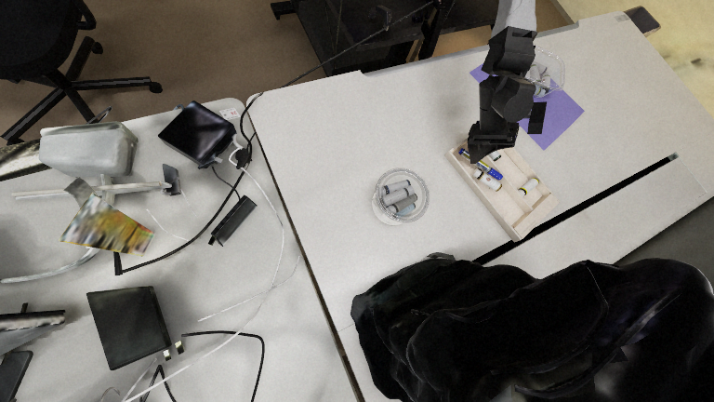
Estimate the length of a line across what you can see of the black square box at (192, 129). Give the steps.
Physical size ≈ 12.2 cm
Opposite edges: (175, 117), (223, 151)
Apparent size = √((223 - 175)² + (151 - 117)²) = 59 px
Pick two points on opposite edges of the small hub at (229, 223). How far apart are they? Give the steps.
Physical size ≈ 10.4 cm
Opposite edges: (215, 240), (251, 200)
Apparent size = √((251 - 215)² + (240 - 200)²) = 54 px
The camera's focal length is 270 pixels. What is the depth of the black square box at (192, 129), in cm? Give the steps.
Depth = focal length · physical size / apparent size = 270 · 12.2 / 59 = 55.8 cm
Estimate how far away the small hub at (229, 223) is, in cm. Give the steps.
Depth = focal length · physical size / apparent size = 270 · 10.4 / 54 = 52.0 cm
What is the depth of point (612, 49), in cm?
104.7
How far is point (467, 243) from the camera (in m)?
0.68
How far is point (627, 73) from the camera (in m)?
1.02
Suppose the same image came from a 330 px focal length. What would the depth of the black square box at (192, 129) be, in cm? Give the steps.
Depth = focal length · physical size / apparent size = 330 · 12.2 / 59 = 68.2 cm
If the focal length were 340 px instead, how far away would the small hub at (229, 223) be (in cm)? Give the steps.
Depth = focal length · physical size / apparent size = 340 · 10.4 / 54 = 65.5 cm
